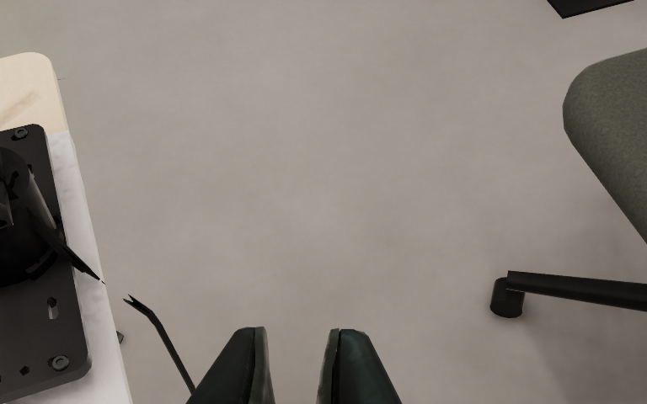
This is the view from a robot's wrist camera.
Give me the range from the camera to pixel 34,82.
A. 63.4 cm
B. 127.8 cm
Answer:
A
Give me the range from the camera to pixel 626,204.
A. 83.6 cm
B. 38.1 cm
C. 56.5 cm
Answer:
A
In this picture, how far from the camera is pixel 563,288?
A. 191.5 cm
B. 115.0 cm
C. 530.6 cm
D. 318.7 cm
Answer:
B
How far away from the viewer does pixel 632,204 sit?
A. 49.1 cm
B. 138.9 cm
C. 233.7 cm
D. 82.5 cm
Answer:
D
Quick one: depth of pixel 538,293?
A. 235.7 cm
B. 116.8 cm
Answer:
B
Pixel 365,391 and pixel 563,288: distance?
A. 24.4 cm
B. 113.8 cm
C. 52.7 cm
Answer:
B
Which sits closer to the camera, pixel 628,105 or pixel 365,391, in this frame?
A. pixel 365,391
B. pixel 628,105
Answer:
A
